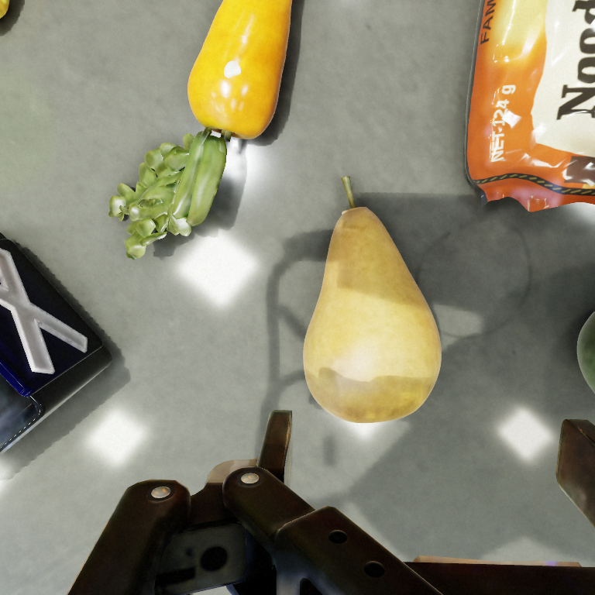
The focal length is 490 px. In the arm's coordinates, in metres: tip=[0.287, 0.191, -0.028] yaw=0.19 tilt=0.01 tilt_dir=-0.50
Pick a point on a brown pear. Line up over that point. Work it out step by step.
Brown pear: at (374, 301)
Going straight down, the gripper lands at: (395, 377)
Error right in the image ≈ -0.008 m
Error up in the image ≈ 0.030 m
Image right, in the arm's axes = (cos(yaw), sin(yaw)) = (cos(0.19), sin(0.19)) = (0.982, 0.189)
Image up, in the arm's axes = (-sin(yaw), cos(yaw)) = (-0.189, 0.982)
Move = error right * image right + error up * image up = -0.008 * (0.982, 0.189) + 0.030 * (-0.189, 0.982) = (-0.014, 0.028) m
New position = tip + move = (0.287, 0.191) + (-0.014, 0.028) = (0.273, 0.219) m
Length of the move = sqrt((-0.014)^2 + 0.028^2) = 0.031 m
Lined up before moving (within 0.02 m)? 0.031 >= 0.02, so no
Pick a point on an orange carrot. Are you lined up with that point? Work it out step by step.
Orange carrot: at (232, 48)
Going straight down, the gripper lands at: (395, 377)
Error right in the image ≈ -0.072 m
Error up in the image ≈ 0.136 m
Image right, in the arm's axes = (cos(yaw), sin(yaw)) = (cos(0.19), sin(0.19)) = (0.982, 0.189)
Image up, in the arm's axes = (-sin(yaw), cos(yaw)) = (-0.189, 0.982)
Move = error right * image right + error up * image up = -0.072 * (0.982, 0.189) + 0.136 * (-0.189, 0.982) = (-0.096, 0.120) m
New position = tip + move = (0.287, 0.191) + (-0.096, 0.120) = (0.191, 0.311) m
Length of the move = sqrt((-0.096)^2 + 0.120^2) = 0.154 m
Lined up (within 0.02 m)? 0.154 >= 0.02, so no
